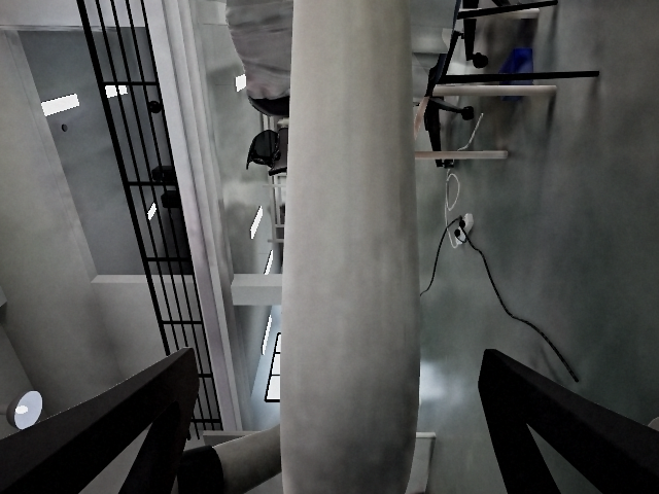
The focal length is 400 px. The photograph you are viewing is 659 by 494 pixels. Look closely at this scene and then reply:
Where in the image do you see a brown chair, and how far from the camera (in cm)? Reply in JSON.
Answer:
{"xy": [497, 89], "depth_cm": 117.7}

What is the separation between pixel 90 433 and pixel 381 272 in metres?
0.061

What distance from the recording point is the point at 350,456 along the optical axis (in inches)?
3.33

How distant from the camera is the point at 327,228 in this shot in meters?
0.090

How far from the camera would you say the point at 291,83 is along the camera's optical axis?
10.9 centimetres

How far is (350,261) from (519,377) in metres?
0.047

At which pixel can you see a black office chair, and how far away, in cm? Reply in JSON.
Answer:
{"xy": [476, 58], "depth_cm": 170.6}

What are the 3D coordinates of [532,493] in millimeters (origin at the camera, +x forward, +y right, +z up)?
(89, 45, -55)

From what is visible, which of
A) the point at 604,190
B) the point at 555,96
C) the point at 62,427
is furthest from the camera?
the point at 555,96

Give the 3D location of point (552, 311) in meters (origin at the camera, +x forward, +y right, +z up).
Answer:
(1.194, 0.667, -0.193)

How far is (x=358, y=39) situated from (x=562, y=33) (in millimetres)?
1358

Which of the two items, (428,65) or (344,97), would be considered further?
(428,65)

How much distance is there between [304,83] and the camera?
0.101m

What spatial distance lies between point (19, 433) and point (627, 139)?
1124 mm

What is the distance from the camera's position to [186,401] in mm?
107

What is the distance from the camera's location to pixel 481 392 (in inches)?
4.45

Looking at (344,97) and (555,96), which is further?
(555,96)

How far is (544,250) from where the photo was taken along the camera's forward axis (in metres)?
1.242

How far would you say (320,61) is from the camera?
0.328ft
